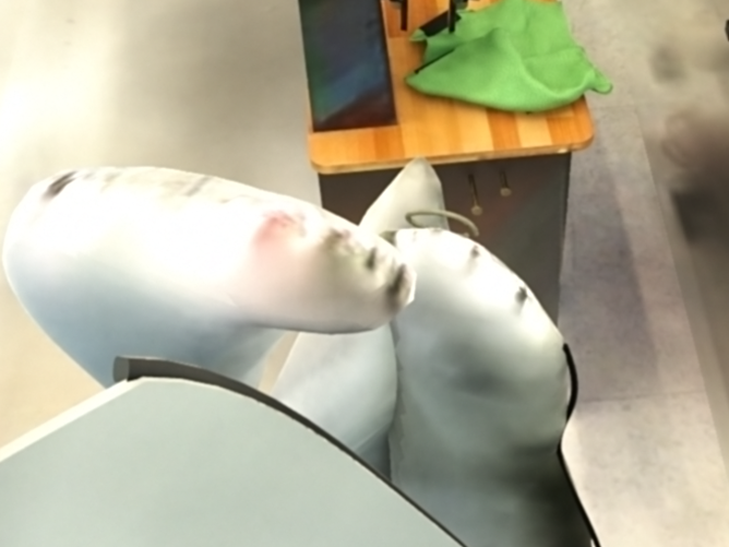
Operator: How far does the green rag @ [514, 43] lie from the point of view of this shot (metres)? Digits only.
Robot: 1.31
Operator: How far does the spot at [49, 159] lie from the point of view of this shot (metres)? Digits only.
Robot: 2.15
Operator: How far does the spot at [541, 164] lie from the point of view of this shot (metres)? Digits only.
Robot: 1.36
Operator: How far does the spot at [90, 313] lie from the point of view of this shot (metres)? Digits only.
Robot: 0.63
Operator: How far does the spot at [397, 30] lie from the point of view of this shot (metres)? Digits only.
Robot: 1.41
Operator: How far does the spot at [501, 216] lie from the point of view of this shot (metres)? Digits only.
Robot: 1.42
